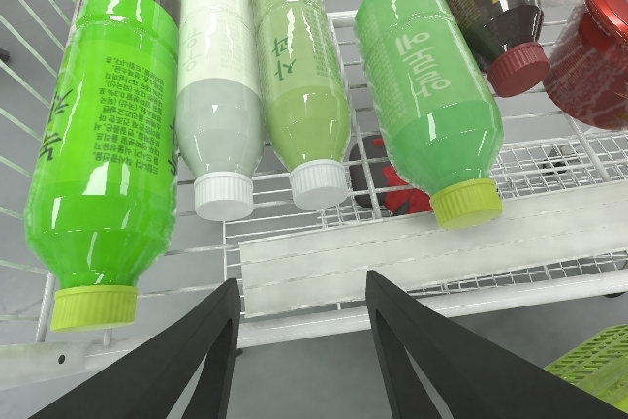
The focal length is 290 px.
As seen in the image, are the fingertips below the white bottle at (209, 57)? yes
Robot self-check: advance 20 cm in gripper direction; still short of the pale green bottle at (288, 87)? no
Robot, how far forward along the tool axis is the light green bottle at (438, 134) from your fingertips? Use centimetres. 5.4
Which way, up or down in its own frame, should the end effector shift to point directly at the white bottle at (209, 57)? up
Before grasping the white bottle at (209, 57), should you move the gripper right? no
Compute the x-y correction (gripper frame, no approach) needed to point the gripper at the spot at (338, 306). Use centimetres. right by 5.7 and down by 23.6
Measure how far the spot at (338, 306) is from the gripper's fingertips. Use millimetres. 326
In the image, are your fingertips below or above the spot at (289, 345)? above
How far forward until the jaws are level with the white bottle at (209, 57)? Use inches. 4.0
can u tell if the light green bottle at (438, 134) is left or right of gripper right
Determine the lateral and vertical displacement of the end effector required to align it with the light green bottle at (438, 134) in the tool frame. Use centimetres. right by 6.9 and up by 4.7
